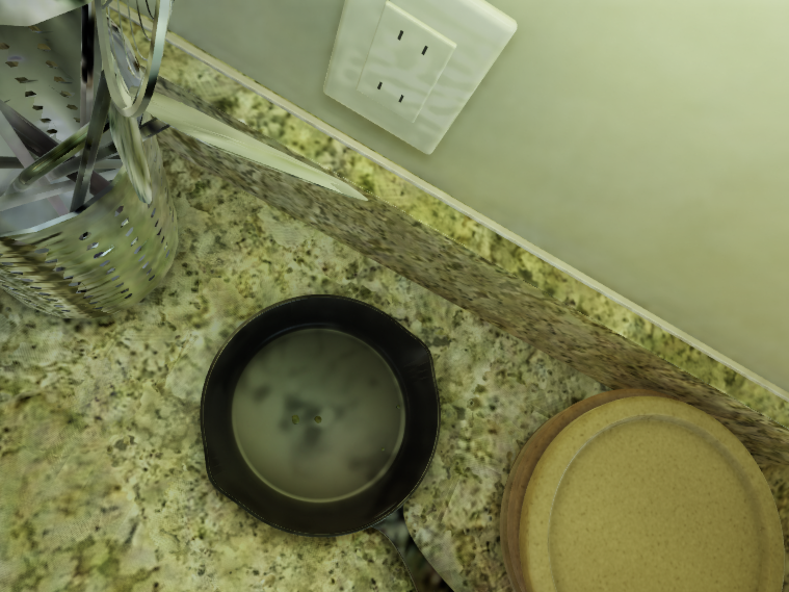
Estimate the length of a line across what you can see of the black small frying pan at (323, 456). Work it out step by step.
Actual size ≈ 13.4 cm
Opposite edges: (224, 495), (431, 464)
Apparent size = sqrt((431 - 224)^2 + (495 - 464)^2) = 209 px
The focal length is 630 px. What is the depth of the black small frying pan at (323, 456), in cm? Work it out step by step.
Distance from the camera = focal length * actual size / apparent size = 630 * 13.4 / 209 = 40.4 cm
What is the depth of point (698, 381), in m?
0.422
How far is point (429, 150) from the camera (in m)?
0.348
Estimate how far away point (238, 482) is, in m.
0.408
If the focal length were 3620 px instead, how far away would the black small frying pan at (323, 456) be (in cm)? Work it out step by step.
Distance from the camera = focal length * actual size / apparent size = 3620 * 13.4 / 209 = 232.1 cm
